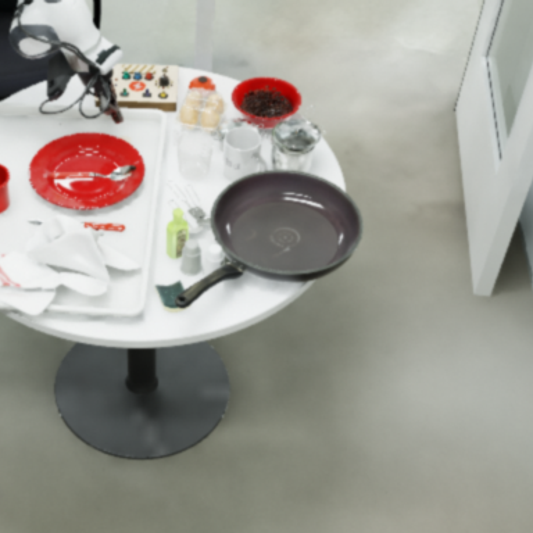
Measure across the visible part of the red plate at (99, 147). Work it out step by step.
Physical size ≈ 26.1 cm
Edges: (27, 170), (145, 170)
Size in pixels = 145 - 27 = 118 px
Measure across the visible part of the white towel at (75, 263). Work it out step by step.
Physical size ≈ 13.2 cm
Edges: (61, 283), (102, 229)
Size in pixels = √((102 - 61)² + (283 - 229)²) = 68 px
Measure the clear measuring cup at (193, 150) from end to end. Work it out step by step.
Physical size ≈ 11.0 cm
Edges: (193, 130), (193, 180)
Size in pixels = 180 - 130 = 50 px
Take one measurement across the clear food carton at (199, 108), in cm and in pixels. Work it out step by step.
Physical size ≈ 10.2 cm
Edges: (182, 101), (222, 119)
Size in pixels = √((222 - 182)² + (119 - 101)²) = 44 px
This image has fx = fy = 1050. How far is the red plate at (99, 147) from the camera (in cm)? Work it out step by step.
Depth = focal length × physical size / size in pixels = 1050 × 26.1 / 118 = 232.2 cm
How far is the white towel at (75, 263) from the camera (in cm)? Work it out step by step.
Depth = focal length × physical size / size in pixels = 1050 × 13.2 / 68 = 203.8 cm
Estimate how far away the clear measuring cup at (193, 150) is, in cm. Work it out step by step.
Depth = focal length × physical size / size in pixels = 1050 × 11.0 / 50 = 231.0 cm
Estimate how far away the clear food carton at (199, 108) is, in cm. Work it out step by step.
Depth = focal length × physical size / size in pixels = 1050 × 10.2 / 44 = 243.4 cm
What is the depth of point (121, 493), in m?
2.659
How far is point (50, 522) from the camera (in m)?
2.605
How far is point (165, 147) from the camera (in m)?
2.411
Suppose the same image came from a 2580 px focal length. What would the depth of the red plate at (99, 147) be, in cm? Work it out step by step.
Depth = focal length × physical size / size in pixels = 2580 × 26.1 / 118 = 570.7 cm
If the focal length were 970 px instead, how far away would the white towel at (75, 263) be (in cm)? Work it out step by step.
Depth = focal length × physical size / size in pixels = 970 × 13.2 / 68 = 188.3 cm
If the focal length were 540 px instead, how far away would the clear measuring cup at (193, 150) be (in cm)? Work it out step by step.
Depth = focal length × physical size / size in pixels = 540 × 11.0 / 50 = 118.8 cm
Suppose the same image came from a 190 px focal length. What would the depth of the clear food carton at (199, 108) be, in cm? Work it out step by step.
Depth = focal length × physical size / size in pixels = 190 × 10.2 / 44 = 44.0 cm
